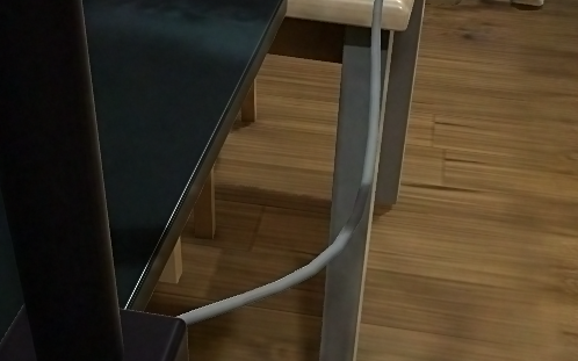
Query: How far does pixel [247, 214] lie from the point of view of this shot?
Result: 1795 mm.
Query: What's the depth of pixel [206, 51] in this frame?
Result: 559 mm.
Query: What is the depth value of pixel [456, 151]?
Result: 2010 mm.
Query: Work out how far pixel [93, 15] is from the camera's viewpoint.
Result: 596 mm.
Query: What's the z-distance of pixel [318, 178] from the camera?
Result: 1907 mm.
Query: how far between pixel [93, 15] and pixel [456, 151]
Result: 1510 mm.
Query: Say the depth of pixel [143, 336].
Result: 339 mm.
